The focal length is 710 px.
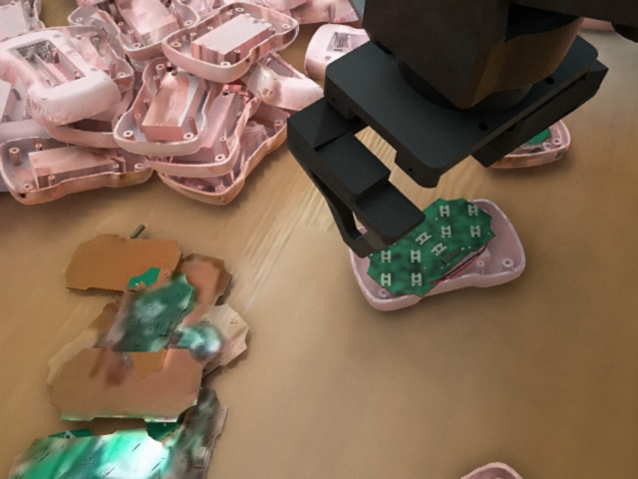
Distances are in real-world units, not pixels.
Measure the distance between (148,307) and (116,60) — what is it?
19.8 centimetres

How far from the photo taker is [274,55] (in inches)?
19.41

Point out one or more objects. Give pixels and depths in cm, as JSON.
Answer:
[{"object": "heaped board", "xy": [89, 390], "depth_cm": 33.8}, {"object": "heaped housing", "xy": [73, 98], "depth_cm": 41.2}, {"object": "green circuit board", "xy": [459, 223], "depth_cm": 38.0}]

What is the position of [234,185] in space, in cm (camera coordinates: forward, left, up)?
(41.8, 5.0, 3.2)

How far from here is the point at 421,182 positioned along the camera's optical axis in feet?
0.88

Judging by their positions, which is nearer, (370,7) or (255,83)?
(370,7)

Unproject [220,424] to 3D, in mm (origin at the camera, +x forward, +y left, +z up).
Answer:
(331, 46, -86)

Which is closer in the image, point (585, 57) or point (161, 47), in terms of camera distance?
point (585, 57)

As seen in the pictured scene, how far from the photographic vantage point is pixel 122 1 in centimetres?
49.3

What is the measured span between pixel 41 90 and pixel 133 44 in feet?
0.27

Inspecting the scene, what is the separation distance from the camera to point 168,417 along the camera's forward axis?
32.7 cm

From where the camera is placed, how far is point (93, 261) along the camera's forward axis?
40.2 centimetres

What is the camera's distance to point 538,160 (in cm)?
41.5

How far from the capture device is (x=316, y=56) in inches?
19.48

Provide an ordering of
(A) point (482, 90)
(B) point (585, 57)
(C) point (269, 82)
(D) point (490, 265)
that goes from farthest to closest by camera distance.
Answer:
(C) point (269, 82) → (D) point (490, 265) → (B) point (585, 57) → (A) point (482, 90)

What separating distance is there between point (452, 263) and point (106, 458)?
191 mm

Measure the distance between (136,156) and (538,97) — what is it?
27.5cm

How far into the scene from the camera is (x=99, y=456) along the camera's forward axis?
0.32 meters
